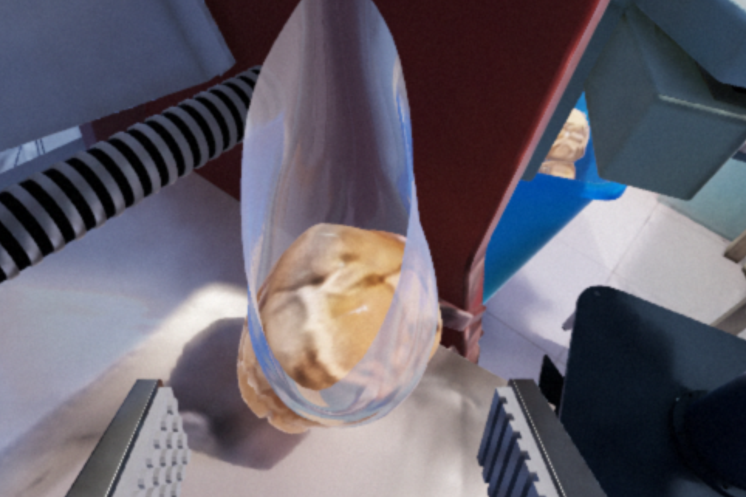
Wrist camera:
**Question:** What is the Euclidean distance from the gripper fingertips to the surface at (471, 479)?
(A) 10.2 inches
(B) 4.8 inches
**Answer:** A

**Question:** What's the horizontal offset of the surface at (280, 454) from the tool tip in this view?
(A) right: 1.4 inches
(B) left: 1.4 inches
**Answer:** B

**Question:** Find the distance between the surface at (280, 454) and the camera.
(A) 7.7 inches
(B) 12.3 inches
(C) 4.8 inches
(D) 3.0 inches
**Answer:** B

